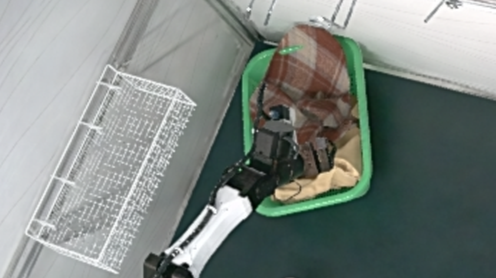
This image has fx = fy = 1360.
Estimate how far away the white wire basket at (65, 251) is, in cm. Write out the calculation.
True span ≈ 37.2 cm
Opposite edges: (69, 256), (151, 80)
Span in the image = √((151 - 69)² + (256 - 80)²) = 194 px
Depth = focal length × true span / span in the image = 1360 × 37.2 / 194 = 260.8 cm
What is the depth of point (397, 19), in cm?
263.7
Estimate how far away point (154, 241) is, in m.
2.93
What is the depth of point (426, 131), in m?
2.84
